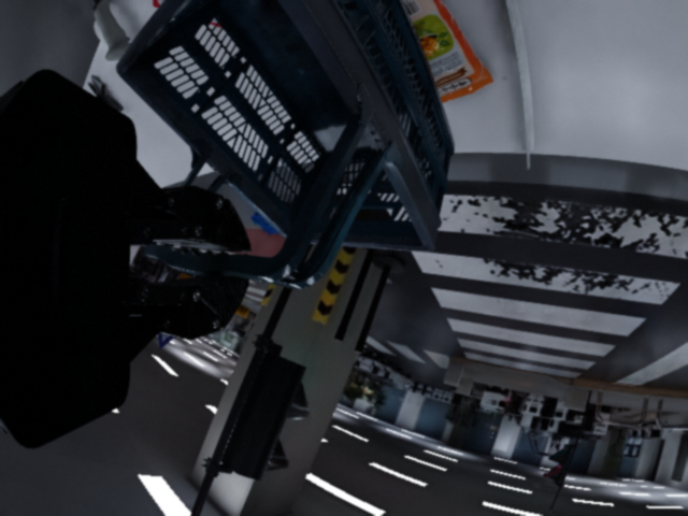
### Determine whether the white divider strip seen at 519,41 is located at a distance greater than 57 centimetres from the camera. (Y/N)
N

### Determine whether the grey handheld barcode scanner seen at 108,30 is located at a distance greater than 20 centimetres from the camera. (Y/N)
Y

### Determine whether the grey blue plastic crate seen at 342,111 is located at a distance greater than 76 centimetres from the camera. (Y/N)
N

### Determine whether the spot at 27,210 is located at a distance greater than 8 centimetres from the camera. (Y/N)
N

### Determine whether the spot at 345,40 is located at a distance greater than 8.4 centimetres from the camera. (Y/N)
Y

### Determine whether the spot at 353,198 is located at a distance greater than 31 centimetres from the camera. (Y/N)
N

